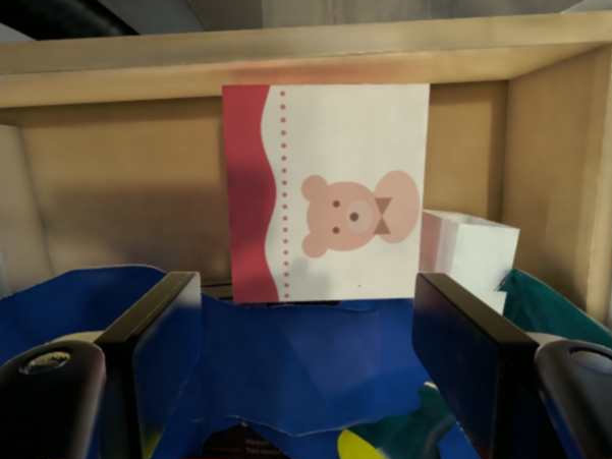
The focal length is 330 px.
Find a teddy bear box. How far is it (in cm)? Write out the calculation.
Pixel: (295, 184)
Edges: (325, 84), (327, 300)
Size in the image = sqrt((327 - 325)^2 + (300 - 84)^2) = 216 px
True size: about 12.8 cm
Depth = focal length * true size / size in the image = 330 * 12.8 / 216 = 19.6 cm
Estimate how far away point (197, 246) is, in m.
0.27
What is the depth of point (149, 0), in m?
0.26
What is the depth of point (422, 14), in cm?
91.6
